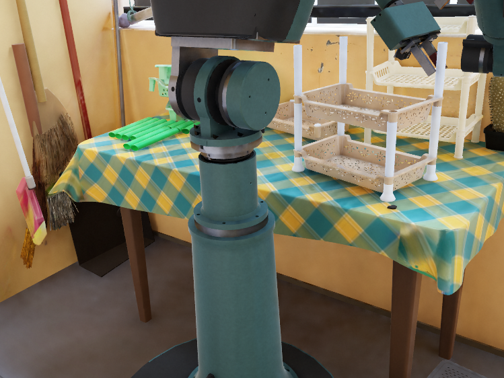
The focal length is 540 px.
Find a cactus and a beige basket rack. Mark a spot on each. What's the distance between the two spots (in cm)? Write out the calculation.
Cactus: pixel (502, 91), depth ≈ 125.5 cm
Beige basket rack: pixel (395, 122), depth ≈ 103.7 cm
Offset across the image ≈ 34.0 cm
Depth offset = 125.5 - 103.7 = 21.8 cm
Distance = sqrt(offset across the image^2 + depth offset^2) = sqrt(34.0^2 + 21.8^2) = 40.4 cm
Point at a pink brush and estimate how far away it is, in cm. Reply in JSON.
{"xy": [24, 187], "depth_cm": 187.2}
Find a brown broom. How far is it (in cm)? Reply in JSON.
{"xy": [58, 124], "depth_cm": 201.5}
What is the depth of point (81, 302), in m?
1.99
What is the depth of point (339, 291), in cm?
188.1
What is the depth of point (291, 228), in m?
1.19
